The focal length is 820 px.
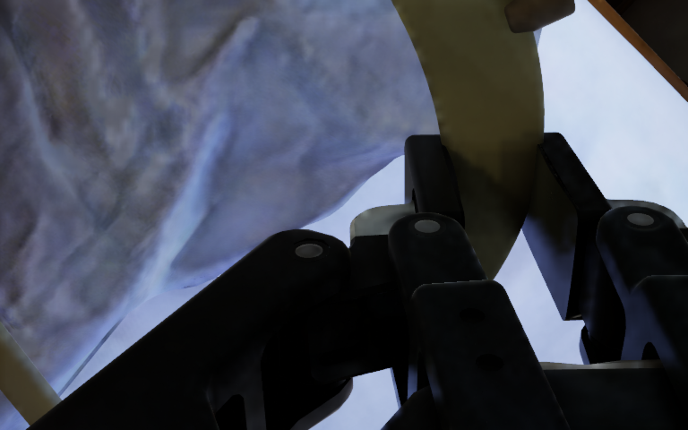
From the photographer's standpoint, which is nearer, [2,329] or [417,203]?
[417,203]

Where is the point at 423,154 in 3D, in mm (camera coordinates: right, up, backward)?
(15, 12, -156)

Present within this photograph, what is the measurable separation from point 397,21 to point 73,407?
175 mm

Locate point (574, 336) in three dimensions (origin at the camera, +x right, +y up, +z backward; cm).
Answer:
(11.9, -6.3, -42.3)

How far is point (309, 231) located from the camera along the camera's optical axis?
126 millimetres

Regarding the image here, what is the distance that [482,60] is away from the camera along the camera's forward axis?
0.151 metres

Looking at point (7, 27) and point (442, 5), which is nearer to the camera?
point (442, 5)

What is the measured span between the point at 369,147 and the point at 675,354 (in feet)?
0.566

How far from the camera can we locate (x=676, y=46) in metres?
1.022

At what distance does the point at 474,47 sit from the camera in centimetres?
15.0

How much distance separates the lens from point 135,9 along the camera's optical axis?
0.235 metres

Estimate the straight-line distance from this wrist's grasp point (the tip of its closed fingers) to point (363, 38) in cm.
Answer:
8.2

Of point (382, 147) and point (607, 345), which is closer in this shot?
point (607, 345)

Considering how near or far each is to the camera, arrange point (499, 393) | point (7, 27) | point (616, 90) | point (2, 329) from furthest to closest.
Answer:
point (616, 90) → point (7, 27) → point (2, 329) → point (499, 393)

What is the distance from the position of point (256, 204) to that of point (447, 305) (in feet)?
0.697

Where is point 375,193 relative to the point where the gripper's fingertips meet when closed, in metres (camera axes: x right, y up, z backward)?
(-0.014, 0.002, -0.201)

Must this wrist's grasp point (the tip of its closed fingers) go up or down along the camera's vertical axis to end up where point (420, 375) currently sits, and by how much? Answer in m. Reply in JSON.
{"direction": "down", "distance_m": 0.029}

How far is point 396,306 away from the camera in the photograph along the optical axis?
0.124 meters

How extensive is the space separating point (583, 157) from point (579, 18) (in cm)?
6.4

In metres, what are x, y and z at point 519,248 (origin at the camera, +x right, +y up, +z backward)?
(0.084, -0.016, -0.396)

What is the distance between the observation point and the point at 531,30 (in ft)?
0.486

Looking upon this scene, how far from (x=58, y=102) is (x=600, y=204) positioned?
18.8 cm

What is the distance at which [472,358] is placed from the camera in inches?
3.60

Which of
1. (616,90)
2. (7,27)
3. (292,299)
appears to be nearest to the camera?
(292,299)

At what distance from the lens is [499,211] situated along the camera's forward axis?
6.59 inches

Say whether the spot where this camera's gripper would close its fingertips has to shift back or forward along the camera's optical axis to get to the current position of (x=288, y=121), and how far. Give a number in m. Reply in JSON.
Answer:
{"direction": "forward", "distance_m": 0.089}

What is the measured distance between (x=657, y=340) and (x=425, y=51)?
0.072 meters
